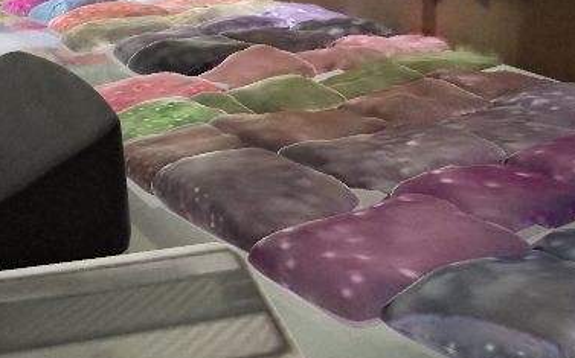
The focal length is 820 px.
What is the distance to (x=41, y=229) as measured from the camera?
21.6 centimetres

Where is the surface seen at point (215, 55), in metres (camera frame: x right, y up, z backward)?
(-0.034, 0.059, -0.393)

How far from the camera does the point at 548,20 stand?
350 millimetres

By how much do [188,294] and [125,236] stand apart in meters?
0.078

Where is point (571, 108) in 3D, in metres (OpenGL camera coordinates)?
(0.102, 0.025, -0.292)

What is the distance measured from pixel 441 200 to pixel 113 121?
0.092m

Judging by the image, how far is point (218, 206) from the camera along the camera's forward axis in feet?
0.748

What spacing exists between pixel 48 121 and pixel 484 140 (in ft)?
0.440

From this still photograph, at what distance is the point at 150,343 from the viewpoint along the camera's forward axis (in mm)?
140

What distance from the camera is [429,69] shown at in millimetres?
361

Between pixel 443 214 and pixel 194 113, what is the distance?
0.122m

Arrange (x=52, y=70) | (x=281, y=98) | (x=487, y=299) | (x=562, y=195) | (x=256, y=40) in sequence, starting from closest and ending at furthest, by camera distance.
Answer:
(x=487, y=299), (x=562, y=195), (x=52, y=70), (x=281, y=98), (x=256, y=40)

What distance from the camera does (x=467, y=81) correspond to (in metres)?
0.334

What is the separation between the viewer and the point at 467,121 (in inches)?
11.37

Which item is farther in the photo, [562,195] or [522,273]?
[562,195]

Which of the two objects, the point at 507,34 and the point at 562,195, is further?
the point at 507,34

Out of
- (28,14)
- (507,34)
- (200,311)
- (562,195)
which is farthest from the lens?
(28,14)

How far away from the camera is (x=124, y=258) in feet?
0.597

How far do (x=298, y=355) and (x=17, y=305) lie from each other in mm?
60

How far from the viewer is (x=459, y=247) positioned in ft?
0.662

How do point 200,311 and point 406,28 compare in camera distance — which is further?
point 406,28

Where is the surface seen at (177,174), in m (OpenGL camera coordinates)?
(-0.033, 0.001, -0.244)

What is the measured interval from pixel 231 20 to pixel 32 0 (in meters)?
0.184
